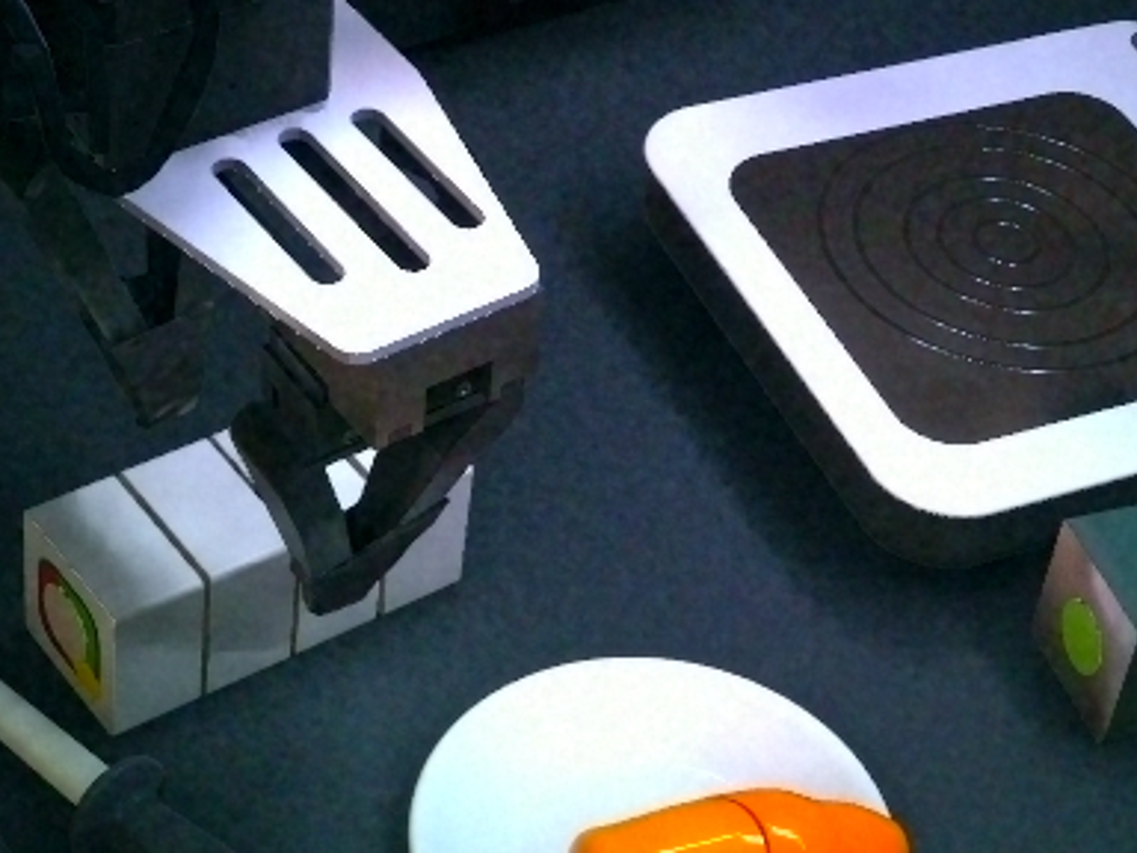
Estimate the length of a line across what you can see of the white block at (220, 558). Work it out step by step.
Actual span: about 5.0 cm
Endpoints: (178, 450), (264, 668)
Span in the image = sqrt((264 - 178)^2 + (668 - 450)^2) = 234 px
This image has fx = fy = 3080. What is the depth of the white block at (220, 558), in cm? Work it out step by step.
Distance from the camera = focal length * actual span / span in the image = 3080 * 5.0 / 234 = 65.8 cm
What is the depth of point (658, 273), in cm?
77.5
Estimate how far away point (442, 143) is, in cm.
56.4
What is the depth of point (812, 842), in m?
0.602
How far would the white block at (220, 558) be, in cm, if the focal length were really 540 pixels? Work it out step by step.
Distance from the camera = focal length * actual span / span in the image = 540 * 5.0 / 234 = 11.5 cm
